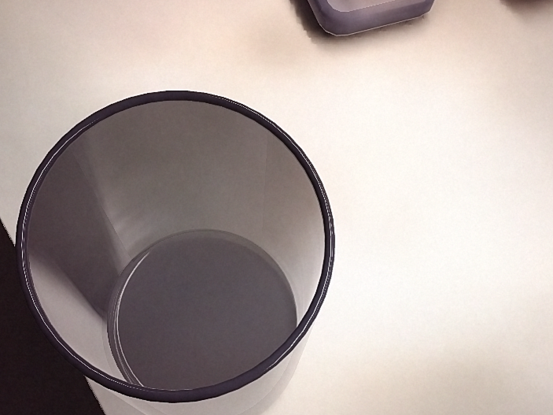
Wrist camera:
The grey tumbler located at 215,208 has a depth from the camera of twenty-four centimetres.
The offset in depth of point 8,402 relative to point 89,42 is sixty-six centimetres.
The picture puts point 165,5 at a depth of thirty-one centimetres.
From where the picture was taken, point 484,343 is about twenty-six centimetres away.
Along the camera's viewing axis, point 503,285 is twenty-seven centimetres out.
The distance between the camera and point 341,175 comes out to twenty-nine centimetres.
